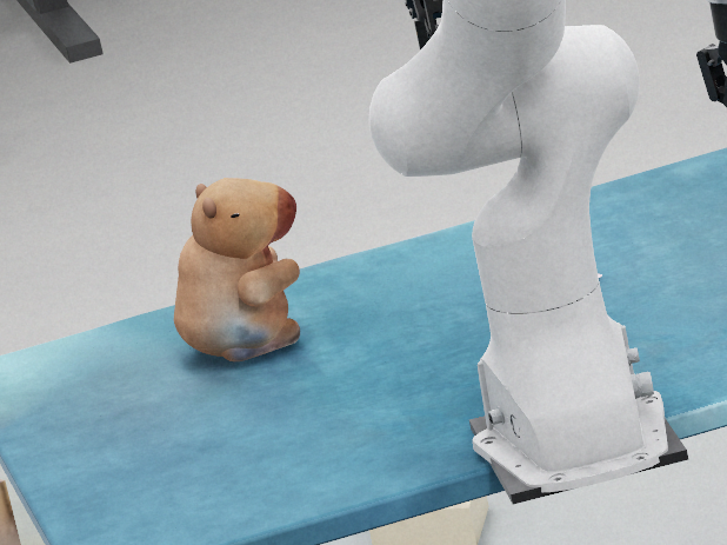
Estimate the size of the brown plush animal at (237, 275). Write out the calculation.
True size ≈ 19.1 cm
Edge pixels: (237, 177), (237, 361)
Size in pixels = 361 - 177 = 184 px
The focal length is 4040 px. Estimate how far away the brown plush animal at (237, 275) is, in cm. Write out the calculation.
Depth = focal length * true size / size in pixels = 4040 * 19.1 / 184 = 419.4 cm
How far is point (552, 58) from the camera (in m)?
3.654
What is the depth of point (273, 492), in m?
3.877
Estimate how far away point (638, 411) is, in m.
3.851
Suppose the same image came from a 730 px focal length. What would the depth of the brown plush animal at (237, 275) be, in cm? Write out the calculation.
Depth = focal length * true size / size in pixels = 730 * 19.1 / 184 = 75.8 cm
